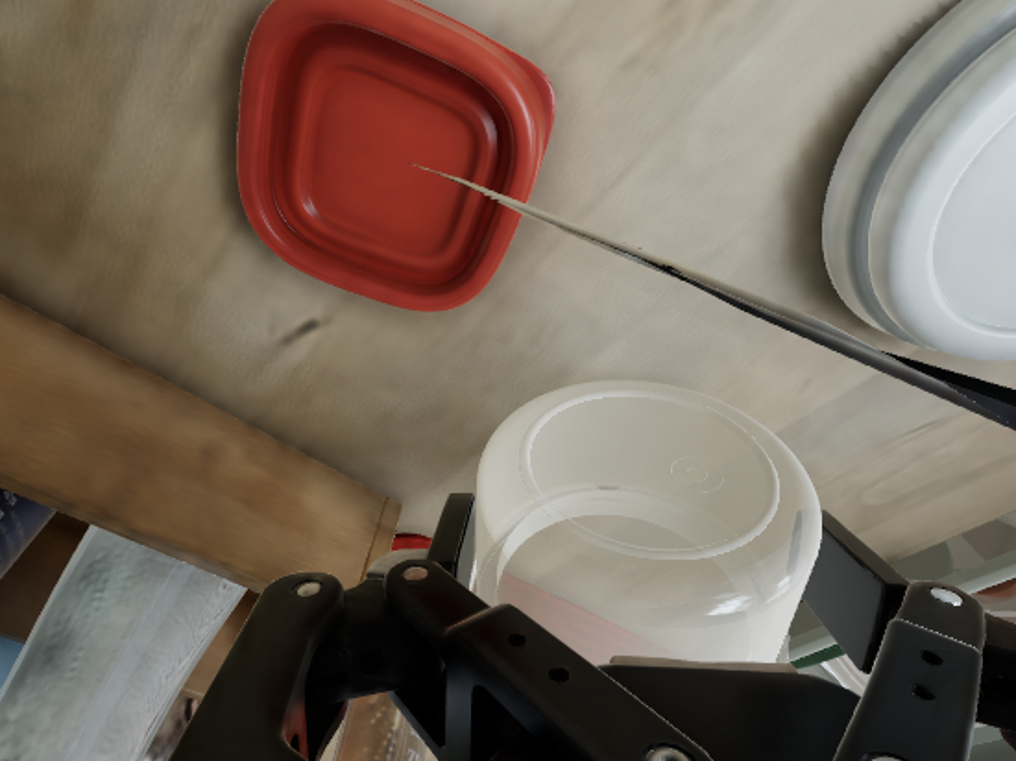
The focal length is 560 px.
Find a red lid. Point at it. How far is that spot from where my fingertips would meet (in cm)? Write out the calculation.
Where the fingertips would meet: at (623, 514), depth: about 16.5 cm
Red lid: at (362, 115), depth: about 12.7 cm
Ahead = object depth - fingertip depth = 12.7 - 16.5 = -3.8 cm
Right of the fingertips: about -6.6 cm
Down from the fingertips: about -9.8 cm
Distance = sqrt(ahead^2 + right^2 + down^2) = sqrt((-3.8)^2 + (-6.6)^2 + (-9.8)^2) = 12.4 cm
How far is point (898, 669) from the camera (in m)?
0.08
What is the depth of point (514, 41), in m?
0.12
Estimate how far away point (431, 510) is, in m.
0.22
